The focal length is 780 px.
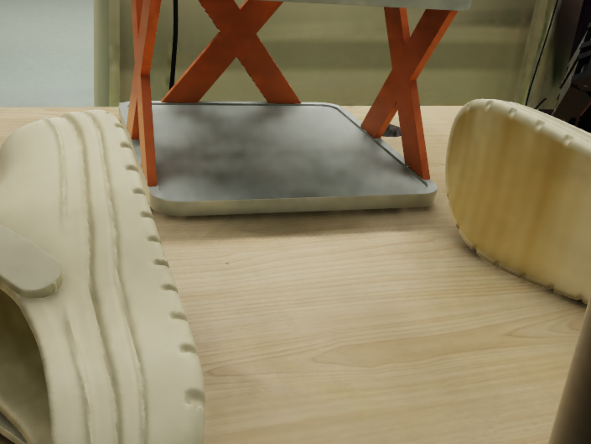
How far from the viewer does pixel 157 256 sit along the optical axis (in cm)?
32.2

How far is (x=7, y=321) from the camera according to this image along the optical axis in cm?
38.7

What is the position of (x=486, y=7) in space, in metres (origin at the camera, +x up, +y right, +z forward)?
(0.577, 0.514, 2.081)

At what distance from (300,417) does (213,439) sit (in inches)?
1.80

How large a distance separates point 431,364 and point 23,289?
234 mm

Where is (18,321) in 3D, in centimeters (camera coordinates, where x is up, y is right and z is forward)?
(-5.0, -14.0, 39.4)

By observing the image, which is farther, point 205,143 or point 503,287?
point 205,143

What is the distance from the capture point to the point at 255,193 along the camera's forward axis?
605 mm

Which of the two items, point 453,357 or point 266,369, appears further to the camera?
point 453,357

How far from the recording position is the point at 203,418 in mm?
266

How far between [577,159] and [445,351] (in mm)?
156

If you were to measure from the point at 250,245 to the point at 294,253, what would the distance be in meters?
0.032

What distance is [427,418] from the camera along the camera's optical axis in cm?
39.2

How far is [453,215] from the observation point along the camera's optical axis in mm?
582

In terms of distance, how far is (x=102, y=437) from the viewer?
0.255 metres

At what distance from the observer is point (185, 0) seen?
1.845 metres

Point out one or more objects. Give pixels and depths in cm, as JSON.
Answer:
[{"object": "cream clog", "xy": [80, 394], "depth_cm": 26.0}]

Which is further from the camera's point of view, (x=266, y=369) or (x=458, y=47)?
(x=458, y=47)
